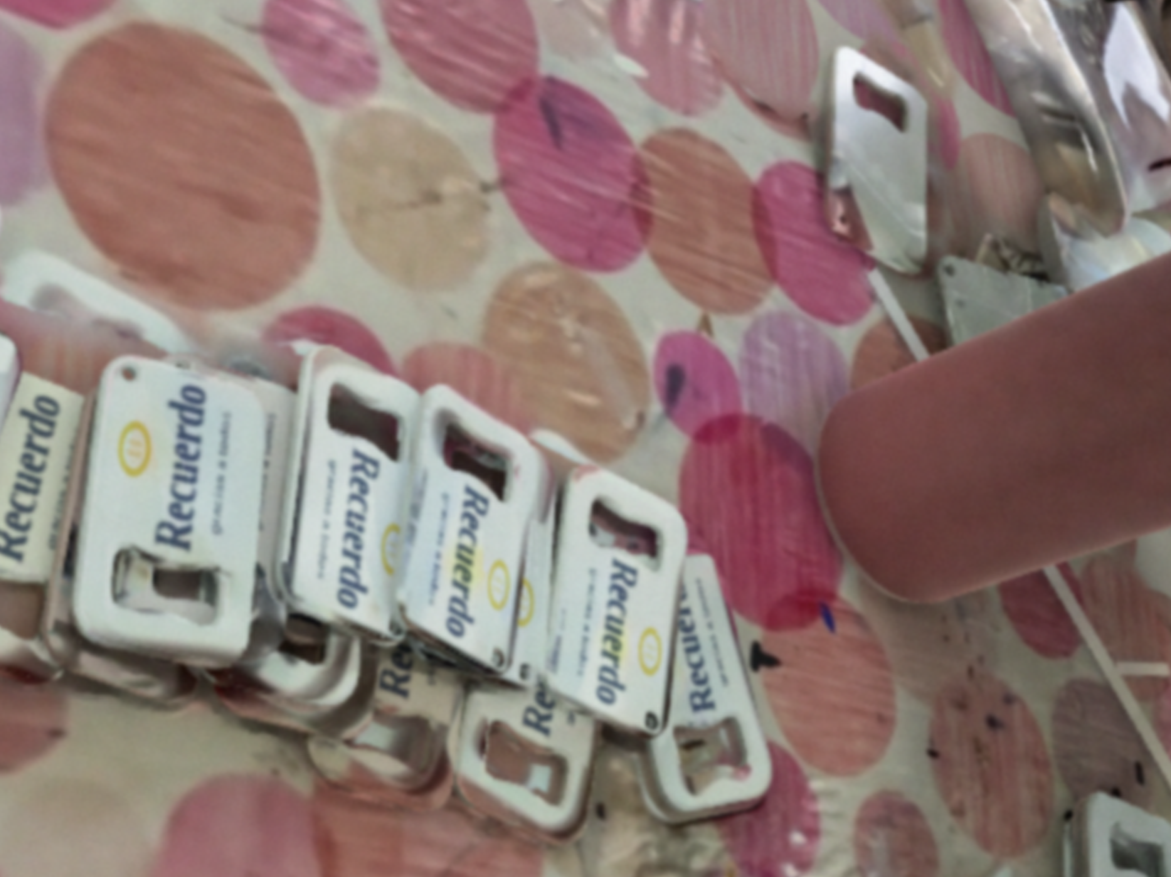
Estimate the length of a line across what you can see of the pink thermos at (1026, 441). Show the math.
Real span ≈ 7.3 cm
Edges: (979, 335), (1077, 556)
Span in the image = √((1077 - 979)² + (556 - 335)²) = 242 px
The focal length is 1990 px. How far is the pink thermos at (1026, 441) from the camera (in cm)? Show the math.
Distance = focal length × real span / span in the image = 1990 × 7.3 / 242 = 60.0 cm
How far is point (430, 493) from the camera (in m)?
0.530
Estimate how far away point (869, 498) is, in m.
0.629
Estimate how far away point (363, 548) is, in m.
0.513
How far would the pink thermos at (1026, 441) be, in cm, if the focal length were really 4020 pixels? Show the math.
Distance = focal length × real span / span in the image = 4020 × 7.3 / 242 = 121.3 cm
